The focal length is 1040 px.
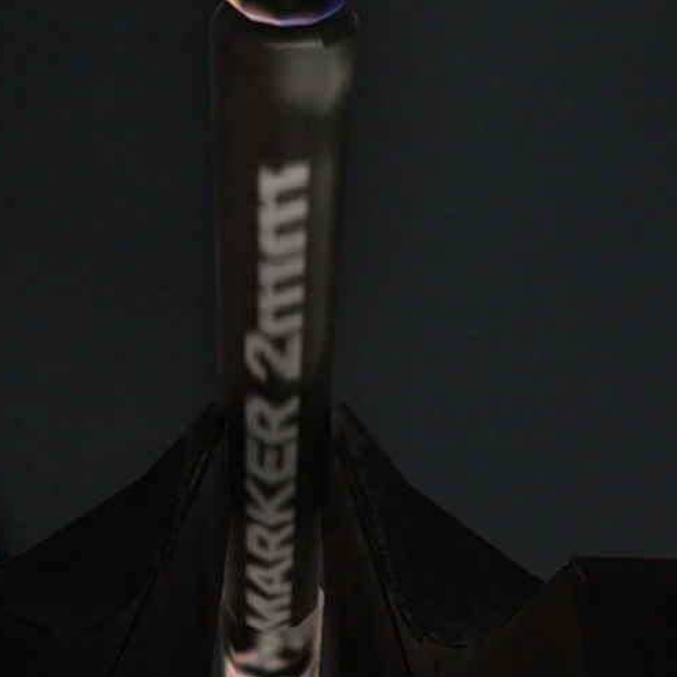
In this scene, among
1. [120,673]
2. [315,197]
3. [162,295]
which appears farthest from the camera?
[162,295]

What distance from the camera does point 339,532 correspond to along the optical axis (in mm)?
119

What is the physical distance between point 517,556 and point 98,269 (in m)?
0.104

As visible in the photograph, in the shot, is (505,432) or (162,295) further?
(505,432)

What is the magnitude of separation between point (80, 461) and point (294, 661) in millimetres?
55

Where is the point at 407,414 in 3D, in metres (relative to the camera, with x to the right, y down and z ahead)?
(0.012, 0.013, 0.182)

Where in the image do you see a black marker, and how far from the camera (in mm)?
(277,448), 135 mm

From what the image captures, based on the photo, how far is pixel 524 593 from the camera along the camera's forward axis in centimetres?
8.0

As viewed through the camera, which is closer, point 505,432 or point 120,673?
point 120,673

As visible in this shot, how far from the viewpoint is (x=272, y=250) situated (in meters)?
0.115

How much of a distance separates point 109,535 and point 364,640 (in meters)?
0.025

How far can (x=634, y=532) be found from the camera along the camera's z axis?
20.5 cm

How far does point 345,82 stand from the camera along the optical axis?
0.106 m

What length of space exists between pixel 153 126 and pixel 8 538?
3.99 inches

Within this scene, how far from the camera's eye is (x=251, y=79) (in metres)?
0.102

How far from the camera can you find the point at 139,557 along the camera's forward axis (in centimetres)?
8.7

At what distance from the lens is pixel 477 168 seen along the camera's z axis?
148 millimetres

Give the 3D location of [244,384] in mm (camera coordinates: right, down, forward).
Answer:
(-12, 6, 129)
